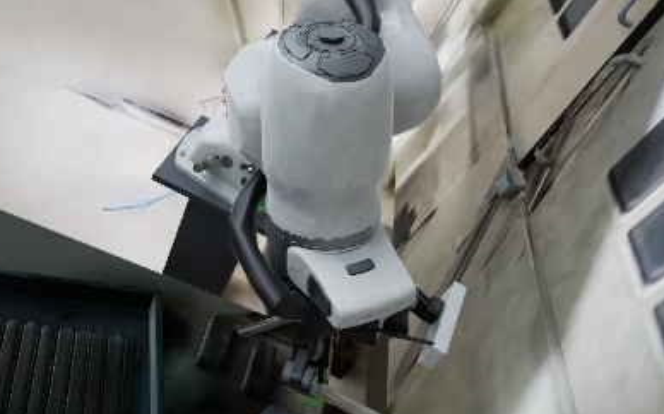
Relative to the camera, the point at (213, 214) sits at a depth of 37.5 inches.
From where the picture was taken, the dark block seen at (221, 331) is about 29.6 inches away.
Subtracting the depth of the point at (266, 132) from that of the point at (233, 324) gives 14.9 inches.
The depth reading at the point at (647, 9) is 33.6 inches.
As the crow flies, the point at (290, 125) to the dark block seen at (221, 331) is 18.0 inches.
